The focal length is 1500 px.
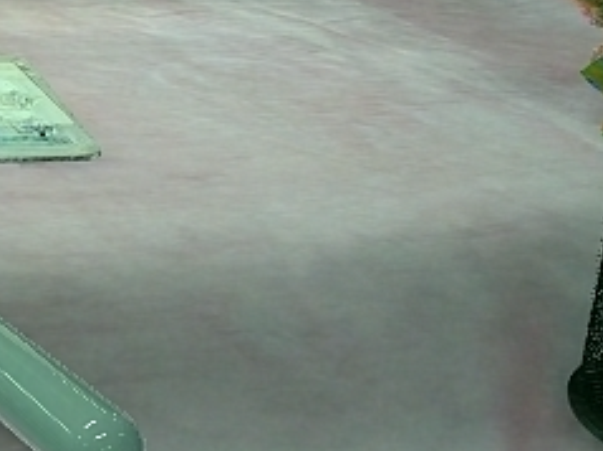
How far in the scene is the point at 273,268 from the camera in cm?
50.6

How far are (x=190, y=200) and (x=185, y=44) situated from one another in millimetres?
272

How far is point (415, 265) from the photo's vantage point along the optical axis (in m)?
0.52

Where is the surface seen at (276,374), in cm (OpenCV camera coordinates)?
(-0.7, 4.2, 42.7)

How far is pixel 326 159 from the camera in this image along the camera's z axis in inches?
24.93

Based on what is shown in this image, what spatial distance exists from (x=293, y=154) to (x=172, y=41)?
21.5 centimetres

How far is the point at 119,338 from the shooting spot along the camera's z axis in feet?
1.44

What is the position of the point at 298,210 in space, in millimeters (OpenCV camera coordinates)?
(-1, -6, 567)

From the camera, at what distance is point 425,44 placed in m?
0.88

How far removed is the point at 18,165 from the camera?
0.59 m

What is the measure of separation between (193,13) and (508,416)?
0.54 m

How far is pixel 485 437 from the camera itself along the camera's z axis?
40.2 cm

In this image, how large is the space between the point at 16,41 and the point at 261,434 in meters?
0.46

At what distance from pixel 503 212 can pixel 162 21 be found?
35.1cm

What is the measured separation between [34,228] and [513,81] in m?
0.35

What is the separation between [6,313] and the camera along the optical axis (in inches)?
17.72

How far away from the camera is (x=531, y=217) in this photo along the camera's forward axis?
58.2 cm

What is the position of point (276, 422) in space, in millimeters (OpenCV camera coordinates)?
(-7, 52, 399)
